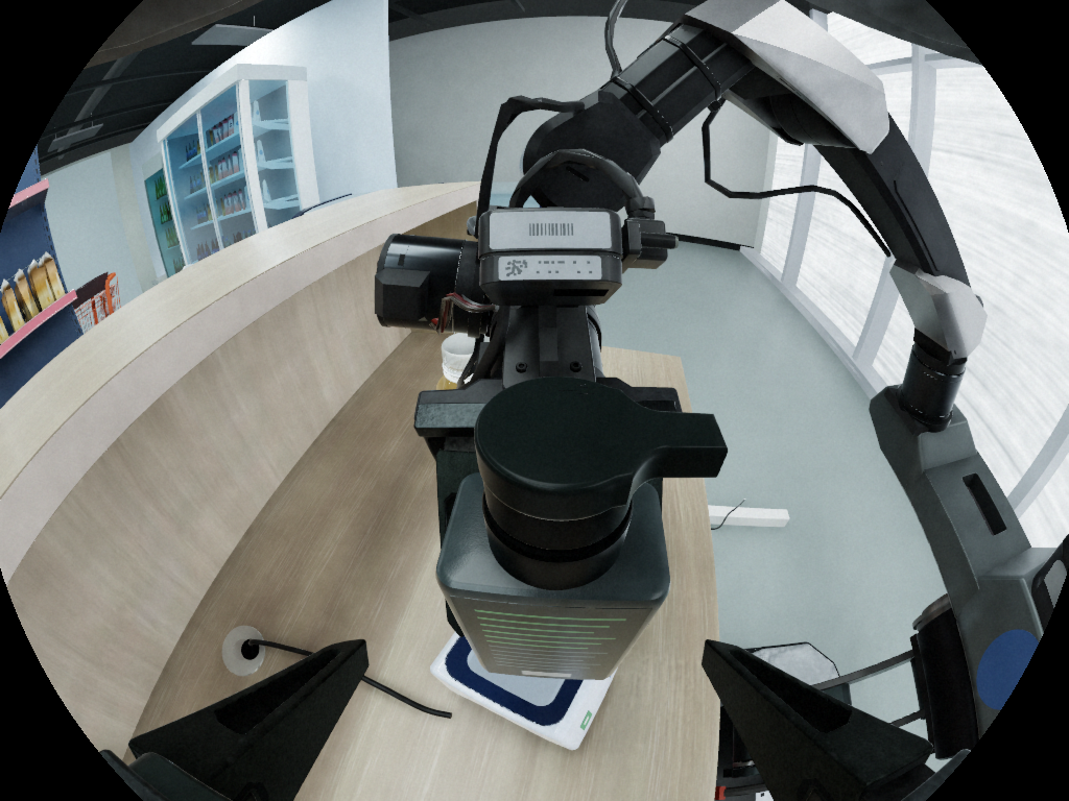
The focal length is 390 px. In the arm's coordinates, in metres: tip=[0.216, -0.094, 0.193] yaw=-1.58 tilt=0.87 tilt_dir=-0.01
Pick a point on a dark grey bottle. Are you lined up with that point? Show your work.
Dark grey bottle: pixel (590, 635)
Going straight down, the gripper lands at: (535, 719)
Error right in the image ~ 0.016 m
Error up in the image ~ 0.011 m
Image right, in the arm's axes = (cos(yaw), sin(yaw)) = (cos(-1.58), sin(-1.58)) = (-0.009, -1.000)
Image up, in the arm's axes = (-sin(yaw), cos(yaw)) = (1.000, -0.009)
Move = error right * image right + error up * image up = 0.016 * (-0.009, -1.000) + 0.011 * (1.000, -0.009) = (0.011, -0.016) m
Goal = tip + move = (0.216, -0.094) + (0.011, -0.016) = (0.227, -0.110) m
Length of the move = sqrt(0.011**2 + (-0.016)**2) = 0.019 m
Lined up (within 0.02 m)? 0.019 < 0.02, so yes
